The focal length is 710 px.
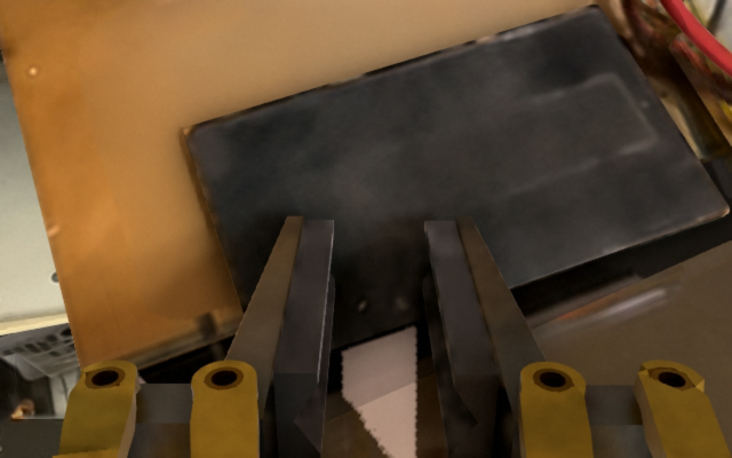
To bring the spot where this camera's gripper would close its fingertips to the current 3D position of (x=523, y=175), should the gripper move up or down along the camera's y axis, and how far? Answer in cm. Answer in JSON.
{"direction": "up", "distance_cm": 2.3}

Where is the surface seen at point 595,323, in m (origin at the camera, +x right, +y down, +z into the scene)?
(0.061, 0.025, 0.189)

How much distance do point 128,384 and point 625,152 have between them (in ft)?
0.514

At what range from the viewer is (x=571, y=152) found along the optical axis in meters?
0.208

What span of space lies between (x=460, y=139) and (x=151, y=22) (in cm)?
11.3

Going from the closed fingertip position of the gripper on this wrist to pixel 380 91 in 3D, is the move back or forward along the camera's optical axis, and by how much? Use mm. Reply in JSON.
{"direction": "forward", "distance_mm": 32}

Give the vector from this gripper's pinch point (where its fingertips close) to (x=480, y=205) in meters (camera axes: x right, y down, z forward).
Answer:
(0.029, -0.014, 0.016)

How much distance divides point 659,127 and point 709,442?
13.6 centimetres

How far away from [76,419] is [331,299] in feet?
0.272

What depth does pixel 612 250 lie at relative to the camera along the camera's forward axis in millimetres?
195

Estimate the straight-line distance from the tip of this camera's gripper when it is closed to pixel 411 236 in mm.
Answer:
16

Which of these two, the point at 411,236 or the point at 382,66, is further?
the point at 382,66

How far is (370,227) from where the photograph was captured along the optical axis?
19.8 cm

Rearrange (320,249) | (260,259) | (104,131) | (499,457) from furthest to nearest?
(104,131), (260,259), (320,249), (499,457)

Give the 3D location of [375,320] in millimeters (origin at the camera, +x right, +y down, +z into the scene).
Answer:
(3, 24, 187)

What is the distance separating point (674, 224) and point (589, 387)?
0.100 m

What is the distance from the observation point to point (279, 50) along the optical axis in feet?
0.766

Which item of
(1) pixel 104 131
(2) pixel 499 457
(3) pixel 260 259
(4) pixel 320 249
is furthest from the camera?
(1) pixel 104 131

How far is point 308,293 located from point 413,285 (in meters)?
0.052

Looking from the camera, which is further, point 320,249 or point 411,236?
point 411,236

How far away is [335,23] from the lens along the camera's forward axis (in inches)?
9.36

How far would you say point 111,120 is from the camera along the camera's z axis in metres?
0.223

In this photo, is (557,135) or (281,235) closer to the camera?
(281,235)

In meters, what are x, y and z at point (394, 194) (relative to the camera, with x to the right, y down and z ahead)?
(0.008, -0.010, 0.203)

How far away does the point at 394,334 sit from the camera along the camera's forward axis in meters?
0.189

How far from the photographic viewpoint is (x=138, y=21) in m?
0.239

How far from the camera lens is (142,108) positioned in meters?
0.225
